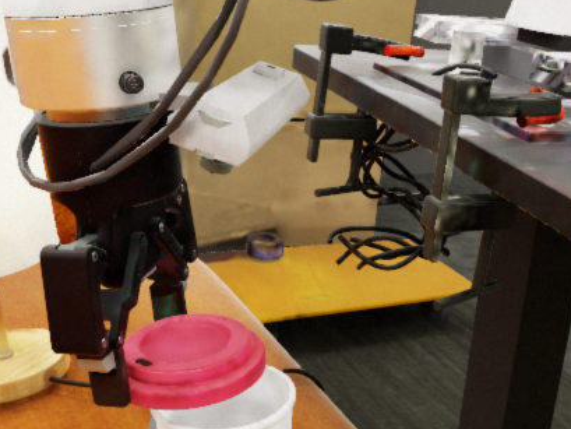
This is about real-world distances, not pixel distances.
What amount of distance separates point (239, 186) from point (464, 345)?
0.656 m

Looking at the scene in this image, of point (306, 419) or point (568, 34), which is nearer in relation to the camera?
point (568, 34)

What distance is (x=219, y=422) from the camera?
1.926 feet

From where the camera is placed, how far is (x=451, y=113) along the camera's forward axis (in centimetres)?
59.6

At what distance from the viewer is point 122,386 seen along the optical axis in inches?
19.03

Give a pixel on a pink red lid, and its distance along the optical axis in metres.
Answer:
(183, 359), 0.507 metres

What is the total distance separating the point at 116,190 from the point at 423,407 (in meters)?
1.320

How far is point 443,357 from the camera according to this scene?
6.147 feet

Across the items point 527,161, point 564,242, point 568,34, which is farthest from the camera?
point 564,242

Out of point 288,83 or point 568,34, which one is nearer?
point 288,83

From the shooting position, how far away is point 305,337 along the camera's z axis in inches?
75.78

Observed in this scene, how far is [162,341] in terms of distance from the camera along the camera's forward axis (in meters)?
0.531

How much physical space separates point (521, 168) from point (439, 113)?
6.04 inches

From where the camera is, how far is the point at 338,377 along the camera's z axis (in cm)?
175.9

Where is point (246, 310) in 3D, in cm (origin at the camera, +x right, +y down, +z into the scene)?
(-5.0, 12.5, 110.1)

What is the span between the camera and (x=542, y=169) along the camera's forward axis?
22.00 inches

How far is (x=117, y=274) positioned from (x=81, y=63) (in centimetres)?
11.8

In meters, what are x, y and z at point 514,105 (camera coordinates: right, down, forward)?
(0.163, -0.077, 0.607)
